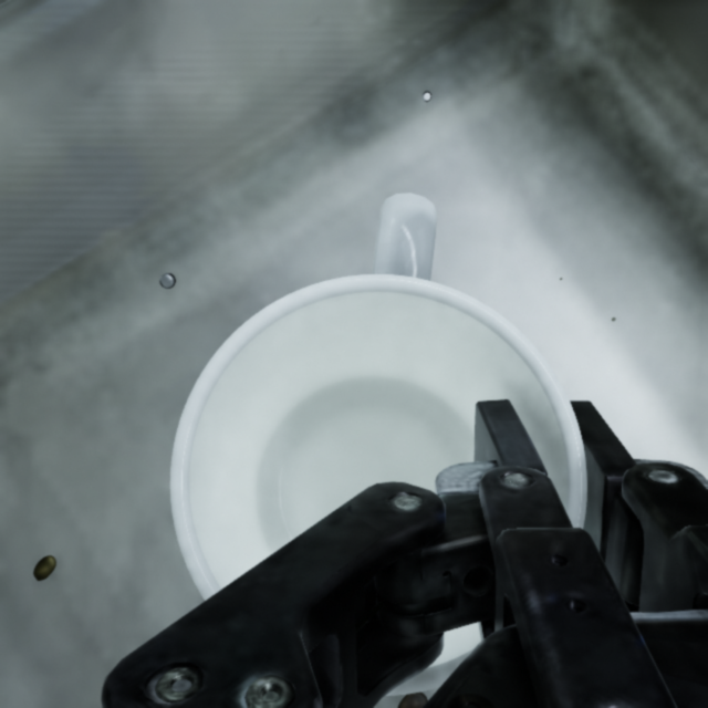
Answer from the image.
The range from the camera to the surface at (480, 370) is 174 millimeters.
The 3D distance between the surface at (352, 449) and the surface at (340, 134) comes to 128 millimeters.
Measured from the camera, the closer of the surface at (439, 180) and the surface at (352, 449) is the surface at (352, 449).
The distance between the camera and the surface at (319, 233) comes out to 294 millimeters.
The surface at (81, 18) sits 182 millimeters from the camera.
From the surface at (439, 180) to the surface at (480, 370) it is 142 millimeters.
